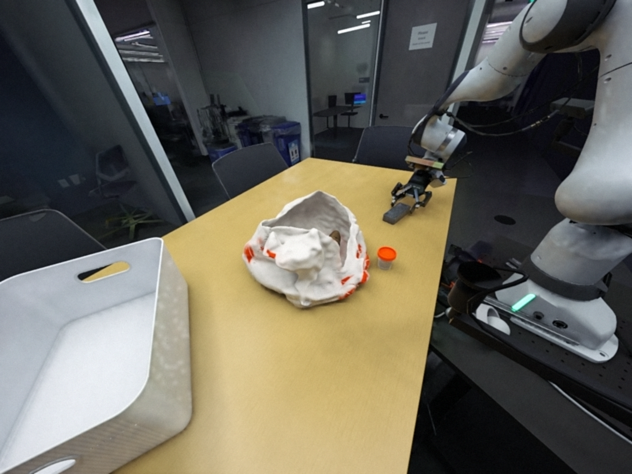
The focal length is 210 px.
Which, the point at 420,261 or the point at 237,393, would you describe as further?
the point at 420,261

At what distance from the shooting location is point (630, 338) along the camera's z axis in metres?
0.48

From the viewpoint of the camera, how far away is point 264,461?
0.31 metres

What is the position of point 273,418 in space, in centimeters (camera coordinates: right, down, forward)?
(-7.1, 30.7, 35.1)

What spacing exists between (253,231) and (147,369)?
55.3cm

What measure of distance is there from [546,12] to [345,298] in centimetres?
65.4

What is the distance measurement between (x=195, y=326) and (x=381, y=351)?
0.42 meters

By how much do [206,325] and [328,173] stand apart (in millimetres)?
989

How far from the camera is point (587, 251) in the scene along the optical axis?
0.41m

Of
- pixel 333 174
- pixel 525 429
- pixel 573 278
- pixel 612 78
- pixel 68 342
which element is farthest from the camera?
pixel 333 174

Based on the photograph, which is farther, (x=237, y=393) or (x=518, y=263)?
(x=518, y=263)

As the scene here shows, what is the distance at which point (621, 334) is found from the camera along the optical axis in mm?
487

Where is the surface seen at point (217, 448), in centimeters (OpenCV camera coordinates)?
(-15.4, 33.1, 32.6)

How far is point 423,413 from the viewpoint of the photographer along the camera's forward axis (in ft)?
3.39

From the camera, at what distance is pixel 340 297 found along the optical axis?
499 millimetres

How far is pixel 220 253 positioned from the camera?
0.70 meters

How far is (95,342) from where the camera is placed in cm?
46.9
